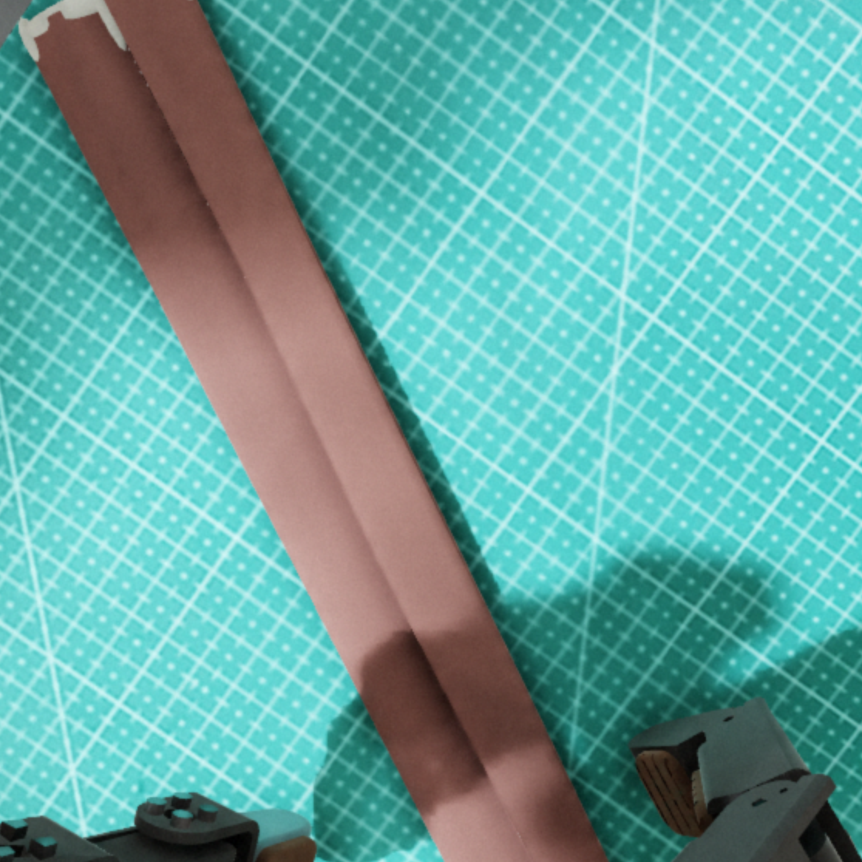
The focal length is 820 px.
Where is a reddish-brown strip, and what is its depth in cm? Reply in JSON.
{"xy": [186, 138], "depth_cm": 17.9}
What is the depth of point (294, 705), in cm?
19.6
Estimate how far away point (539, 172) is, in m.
0.187
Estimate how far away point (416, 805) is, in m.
0.193
